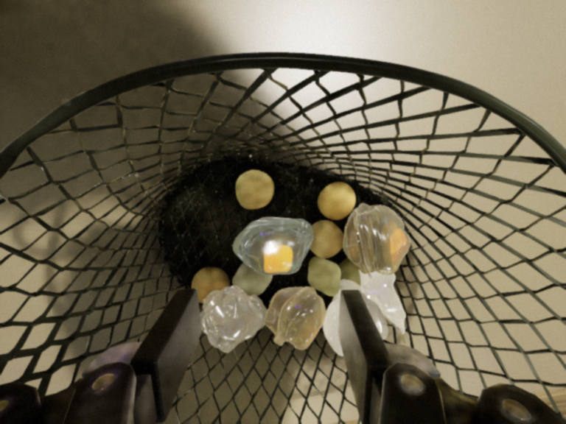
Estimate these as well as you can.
Give the sideways, vertical and forward/back distances from the fingertips to the packet @ (273, 244). Answer in a sentence. Answer: Go 0.0in right, 0.3in up and 1.8in forward.
In the approach direction, what's the distance between the fingertips and the clear wrapper @ (233, 306)? Tell me briefly. Answer: About 2.0in.
need the TCP aimed at the clear wrapper @ (233, 306), camera frame up or down? Tell me briefly. Answer: Down from the camera's view.
Along the approach direction, how far is the yellow-tan disc @ (248, 188) past the fingertips? Tell me briefly. Answer: 2.6in more.
How far is the clear plastic package @ (308, 309) in front of your fingers, counting only the gripper's forward direction? Answer in a sentence. Answer: I'd say 1.6in.
In this wrist-cam shot, is the spot at (380, 33) on the left or the right side of the fingers? Tell me briefly. Answer: Right for the spot at (380, 33).
